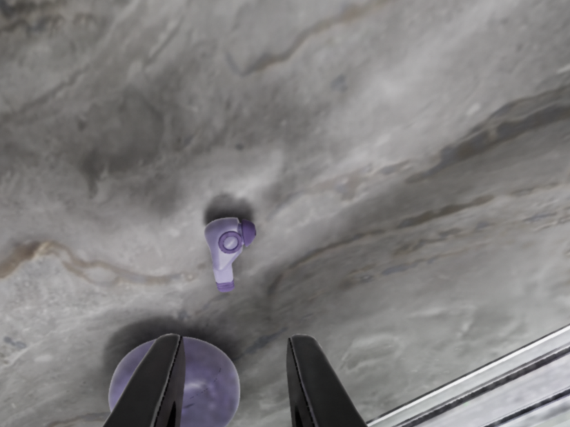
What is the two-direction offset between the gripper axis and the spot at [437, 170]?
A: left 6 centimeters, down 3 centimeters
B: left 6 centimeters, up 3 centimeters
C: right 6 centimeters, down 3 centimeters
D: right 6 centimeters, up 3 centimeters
D
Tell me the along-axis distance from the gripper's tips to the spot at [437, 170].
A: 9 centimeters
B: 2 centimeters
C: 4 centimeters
C
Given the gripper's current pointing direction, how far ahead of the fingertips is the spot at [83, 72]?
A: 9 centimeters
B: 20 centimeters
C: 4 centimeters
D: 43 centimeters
C
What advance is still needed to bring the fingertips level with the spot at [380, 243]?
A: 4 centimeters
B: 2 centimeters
A
